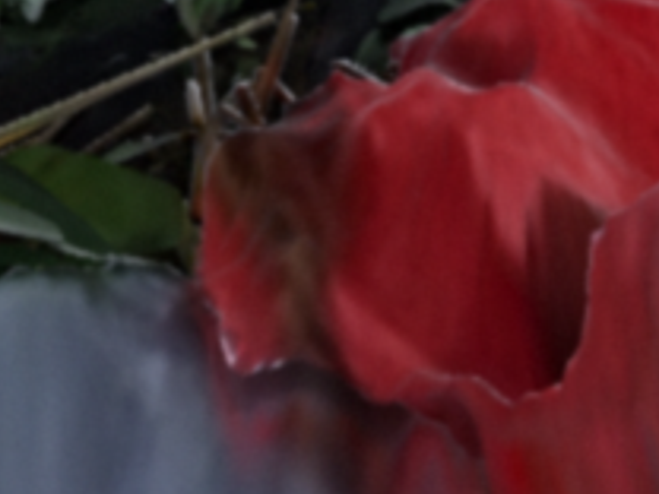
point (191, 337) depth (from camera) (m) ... 0.279
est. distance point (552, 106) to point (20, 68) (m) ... 0.199
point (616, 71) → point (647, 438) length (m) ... 0.117
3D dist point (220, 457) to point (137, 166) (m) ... 0.130
